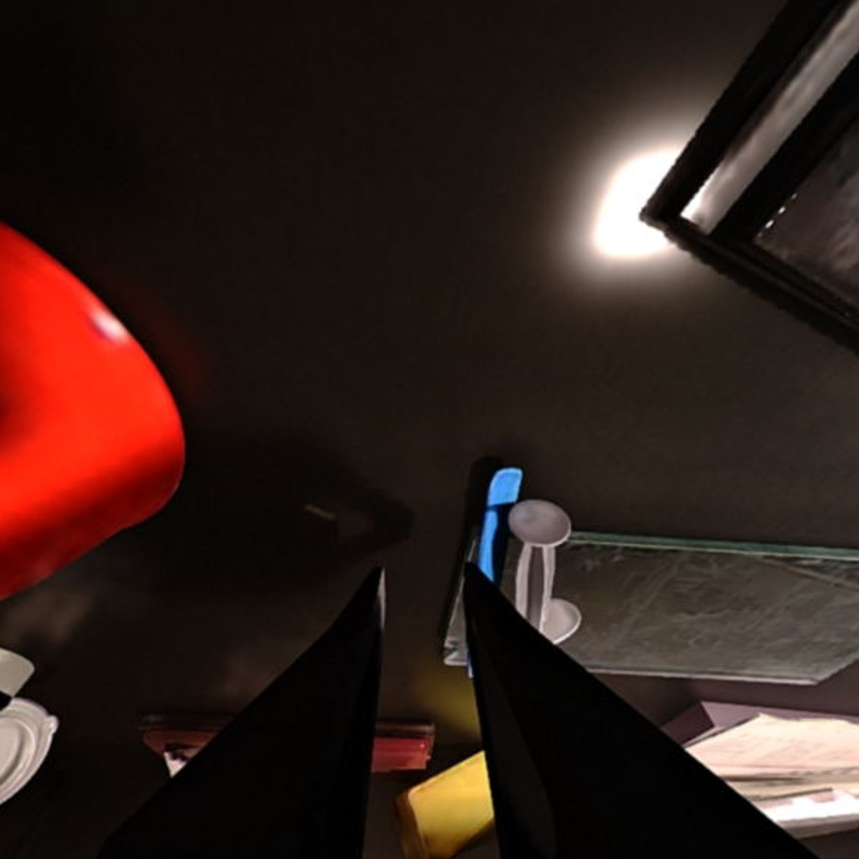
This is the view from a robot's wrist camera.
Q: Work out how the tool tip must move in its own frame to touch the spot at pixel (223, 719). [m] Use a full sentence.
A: It's 0.129 m to the left, 0.185 m down and 0.060 m forward in the gripper's frame.
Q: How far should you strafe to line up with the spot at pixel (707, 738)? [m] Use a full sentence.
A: Compared with the fingertips, the spot at pixel (707, 738) sits off to the side by 0.161 m to the right.
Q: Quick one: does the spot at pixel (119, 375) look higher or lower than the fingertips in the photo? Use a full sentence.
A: In the photo, the spot at pixel (119, 375) appears higher than the fingertips.
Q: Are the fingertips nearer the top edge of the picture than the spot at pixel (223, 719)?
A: Yes.
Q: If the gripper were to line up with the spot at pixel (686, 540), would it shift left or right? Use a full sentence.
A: Measured against the claw, the spot at pixel (686, 540) lies right.
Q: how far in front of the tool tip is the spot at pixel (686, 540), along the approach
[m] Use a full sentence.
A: The approach depth from the fingertips to the spot at pixel (686, 540) is about 0.027 m.
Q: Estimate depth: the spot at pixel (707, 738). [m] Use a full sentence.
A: In camera coordinates, the spot at pixel (707, 738) has a depth of 0.187 m.
